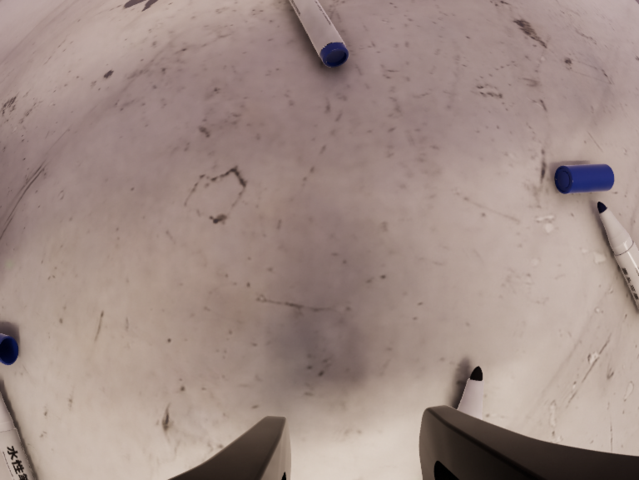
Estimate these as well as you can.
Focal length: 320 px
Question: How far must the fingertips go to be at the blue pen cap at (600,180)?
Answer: Around 14.9 centimetres.

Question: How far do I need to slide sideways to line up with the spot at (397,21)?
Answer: 3.4 centimetres right.

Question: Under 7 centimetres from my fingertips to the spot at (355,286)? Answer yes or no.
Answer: Yes.

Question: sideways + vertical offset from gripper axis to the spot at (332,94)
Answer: 0.2 centimetres left, 10.3 centimetres up.

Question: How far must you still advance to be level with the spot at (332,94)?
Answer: Around 7.5 centimetres.

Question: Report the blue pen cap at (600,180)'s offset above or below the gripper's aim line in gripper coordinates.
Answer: 7.0 centimetres up.

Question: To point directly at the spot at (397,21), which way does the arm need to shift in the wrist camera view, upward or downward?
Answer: Up.

